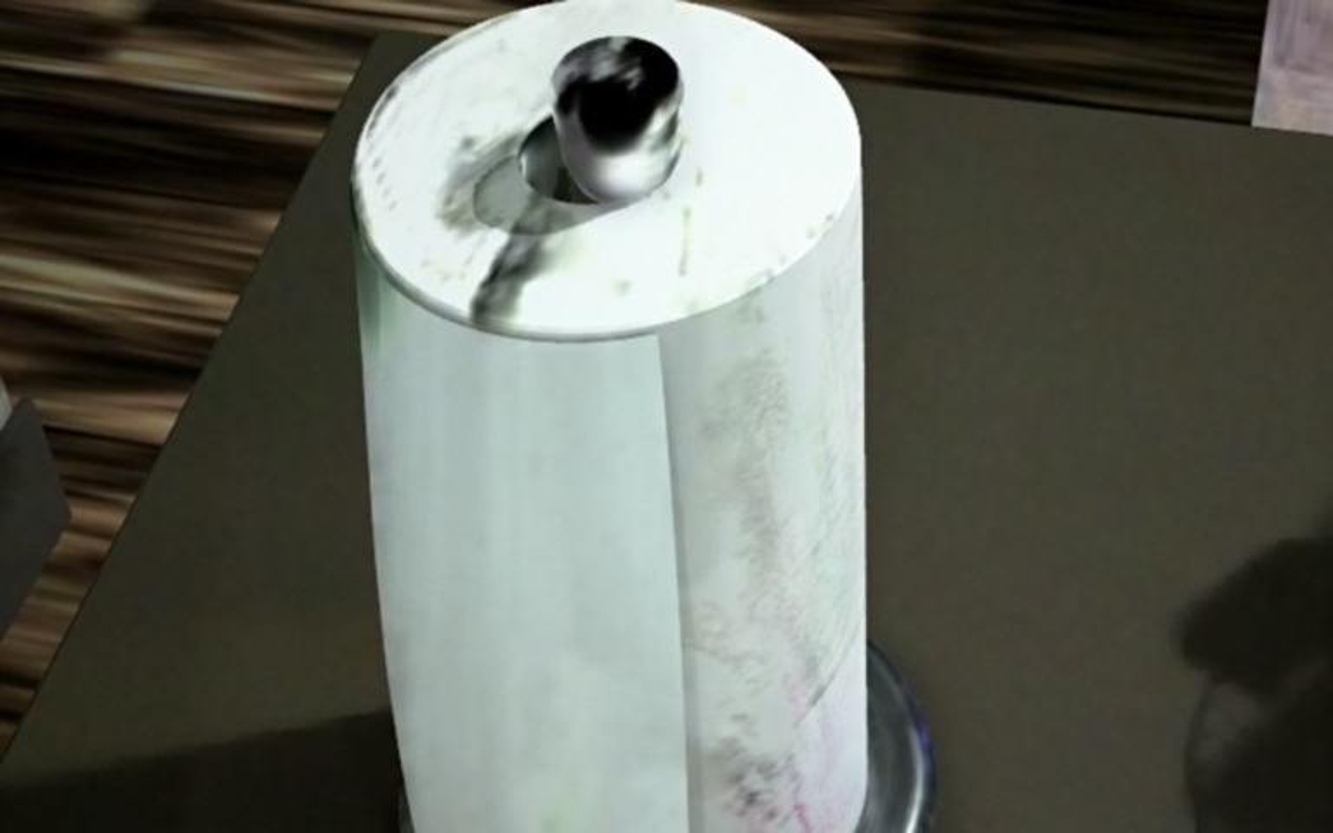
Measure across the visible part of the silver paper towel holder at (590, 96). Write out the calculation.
Actual span: about 4.3 cm
Edge pixels: (616, 36), (616, 200)
Span in the image = 200 - 36 = 164 px
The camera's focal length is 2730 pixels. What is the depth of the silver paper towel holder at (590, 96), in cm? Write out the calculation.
Distance from the camera = focal length * actual span / span in the image = 2730 * 4.3 / 164 = 71.6 cm
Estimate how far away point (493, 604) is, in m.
0.751
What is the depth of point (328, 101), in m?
2.687
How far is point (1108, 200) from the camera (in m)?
1.162
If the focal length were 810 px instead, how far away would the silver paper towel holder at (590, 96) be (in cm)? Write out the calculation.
Distance from the camera = focal length * actual span / span in the image = 810 * 4.3 / 164 = 21.2 cm
